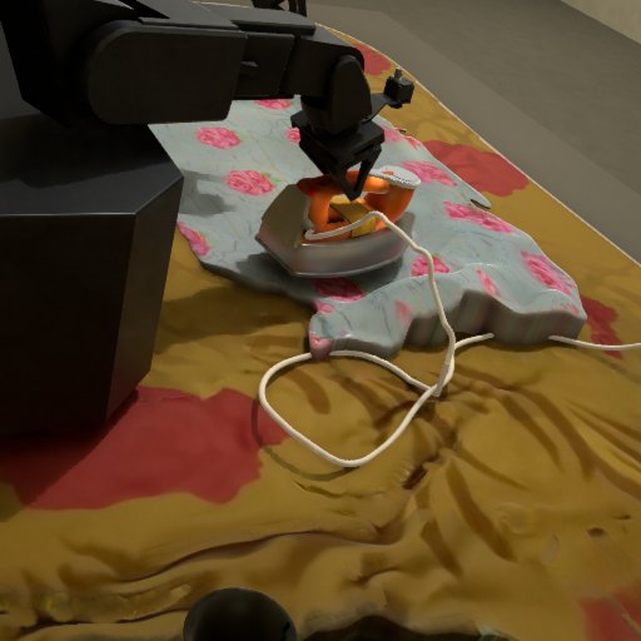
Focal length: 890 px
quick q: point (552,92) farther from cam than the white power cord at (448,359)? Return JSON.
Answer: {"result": true}
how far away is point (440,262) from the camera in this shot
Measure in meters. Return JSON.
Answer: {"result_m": 1.207}
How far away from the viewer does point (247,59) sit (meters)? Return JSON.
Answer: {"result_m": 0.827}
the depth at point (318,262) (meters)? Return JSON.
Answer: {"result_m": 1.048}
